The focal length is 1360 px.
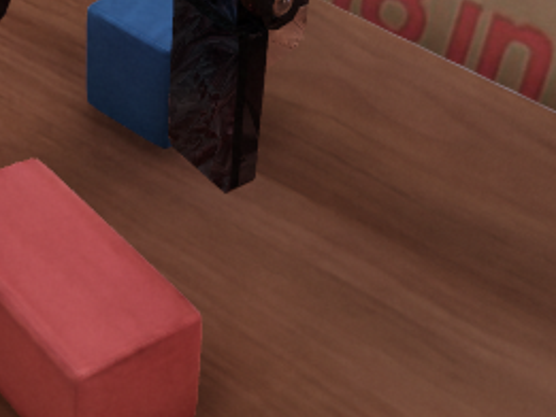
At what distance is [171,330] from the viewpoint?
252 mm

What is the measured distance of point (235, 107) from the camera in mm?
259

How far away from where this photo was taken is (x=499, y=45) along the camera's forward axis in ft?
1.314

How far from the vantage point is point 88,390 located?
244 millimetres

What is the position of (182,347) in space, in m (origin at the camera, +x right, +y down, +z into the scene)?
(-0.018, 0.026, 0.256)

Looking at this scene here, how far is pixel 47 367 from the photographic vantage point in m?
0.249

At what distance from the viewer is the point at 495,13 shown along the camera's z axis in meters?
0.399

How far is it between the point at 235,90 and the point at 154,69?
0.251 feet

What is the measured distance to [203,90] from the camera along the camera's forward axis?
0.871ft

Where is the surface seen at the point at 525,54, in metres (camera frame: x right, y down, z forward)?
(0.072, -0.045, 0.396)

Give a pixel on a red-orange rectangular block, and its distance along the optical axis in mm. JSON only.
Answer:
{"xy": [37, 256], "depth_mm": 264}

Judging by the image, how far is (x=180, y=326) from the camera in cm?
25.3
